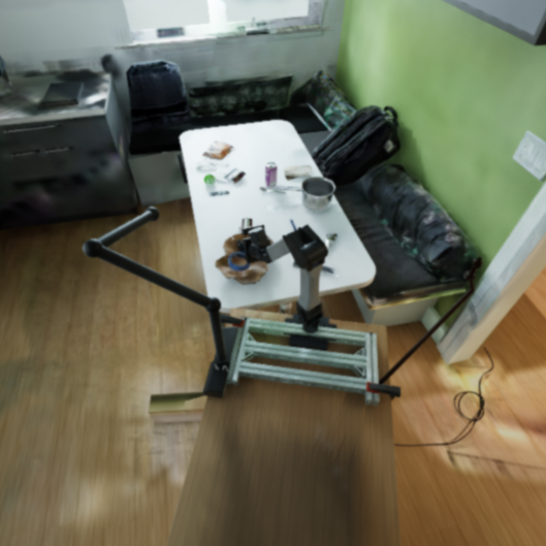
[INFO] front-most of the silver metal pot at (x=317, y=199), the black backpack at (x=345, y=155): the silver metal pot
[INFO] the black bolster at (x=436, y=248) camera range: 1.83 metres
[INFO] the point at (x=292, y=518) z distance from camera: 1.04 metres
[INFO] estimated depth of the point at (x=474, y=314): 1.89 metres
[INFO] the point at (x=124, y=439) distance from lens: 1.88 metres
